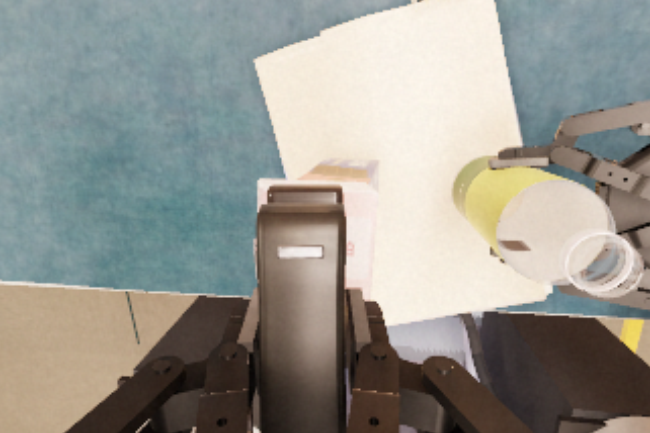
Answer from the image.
Reaching the bottle seen at <533, 237> means the fingers travel 117 mm right, 8 mm up and 60 mm forward.
